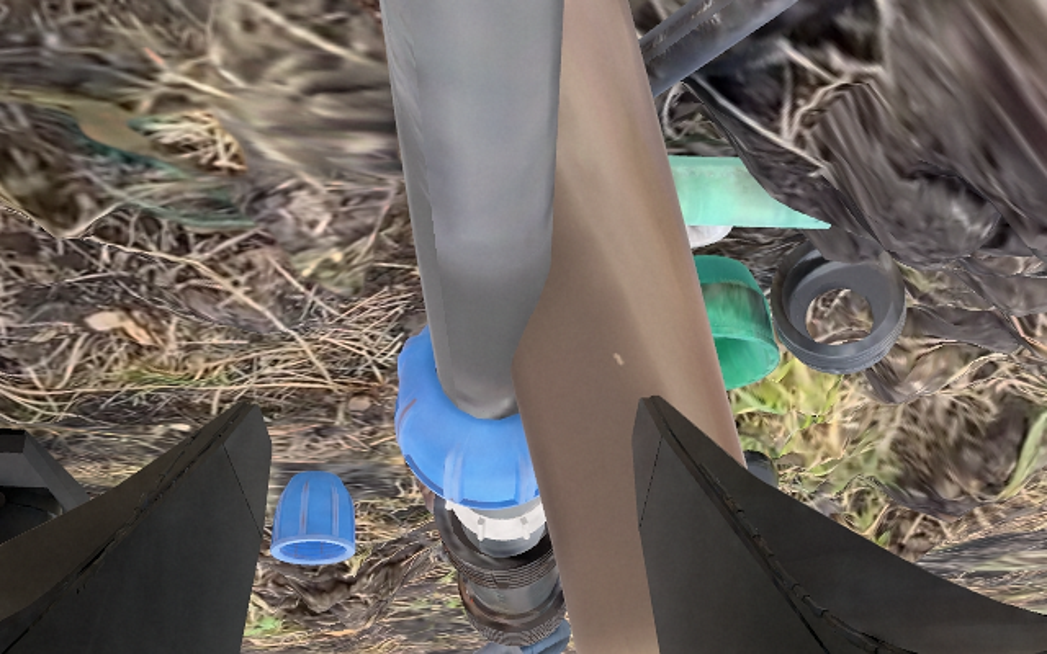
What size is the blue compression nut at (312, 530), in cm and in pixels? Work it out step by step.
Physical size: about 6.5 cm
Opposite edges: (312, 470), (312, 564)
Apparent size = 564 - 470 = 94 px
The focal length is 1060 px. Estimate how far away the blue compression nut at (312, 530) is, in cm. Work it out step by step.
Distance from the camera = focal length * physical size / apparent size = 1060 * 6.5 / 94 = 73.3 cm
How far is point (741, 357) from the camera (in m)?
0.515
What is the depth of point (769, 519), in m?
0.098
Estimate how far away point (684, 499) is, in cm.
11.7
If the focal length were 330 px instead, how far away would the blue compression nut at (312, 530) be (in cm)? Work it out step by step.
Distance from the camera = focal length * physical size / apparent size = 330 * 6.5 / 94 = 22.8 cm
